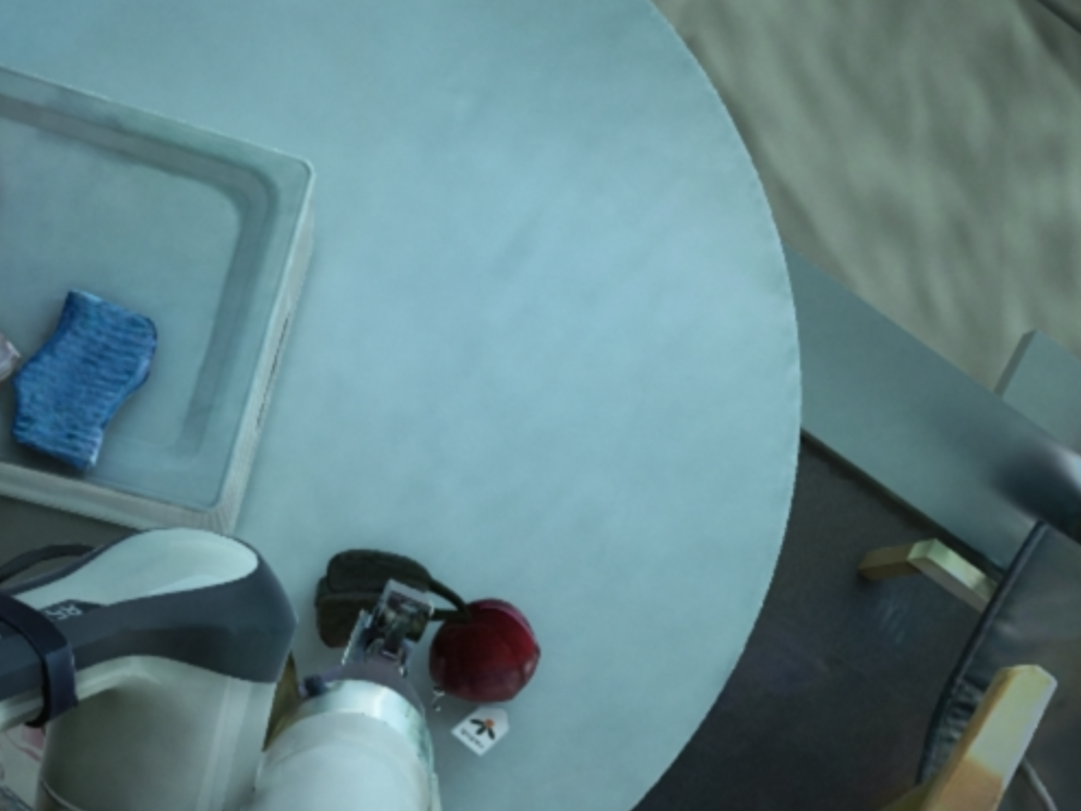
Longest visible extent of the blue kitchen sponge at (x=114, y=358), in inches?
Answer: approx. 4.3 in
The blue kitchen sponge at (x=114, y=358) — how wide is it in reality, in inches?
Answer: approx. 2.5 in
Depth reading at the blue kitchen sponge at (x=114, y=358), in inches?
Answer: approx. 36.1 in
